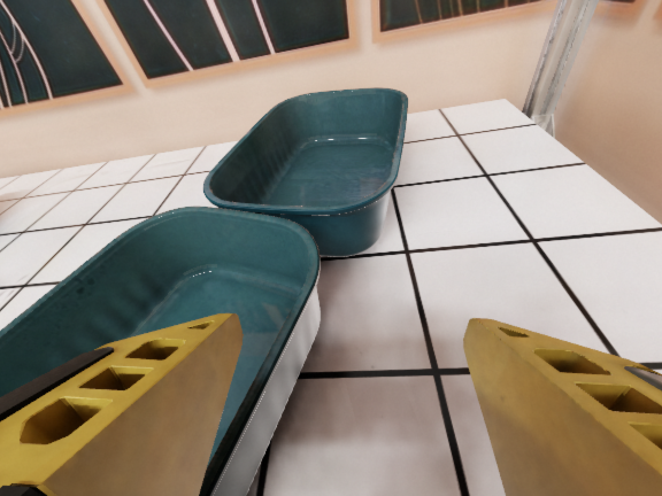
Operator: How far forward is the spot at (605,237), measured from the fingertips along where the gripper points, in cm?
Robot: 13 centimetres
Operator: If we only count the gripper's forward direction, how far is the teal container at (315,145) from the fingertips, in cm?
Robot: 34 centimetres
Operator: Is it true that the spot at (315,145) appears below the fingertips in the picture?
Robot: No
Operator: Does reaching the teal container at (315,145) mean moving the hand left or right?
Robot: Left
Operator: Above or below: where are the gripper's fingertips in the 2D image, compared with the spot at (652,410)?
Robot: Above
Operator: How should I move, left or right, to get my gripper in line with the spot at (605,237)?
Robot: Right
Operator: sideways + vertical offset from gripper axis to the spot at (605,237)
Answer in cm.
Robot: Right by 20 centimetres; down by 3 centimetres
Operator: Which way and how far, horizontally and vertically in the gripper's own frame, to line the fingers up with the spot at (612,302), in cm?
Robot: Right by 17 centimetres; down by 5 centimetres
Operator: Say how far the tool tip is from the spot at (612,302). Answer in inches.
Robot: 8 inches
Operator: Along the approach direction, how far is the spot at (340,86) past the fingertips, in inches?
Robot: 16 inches
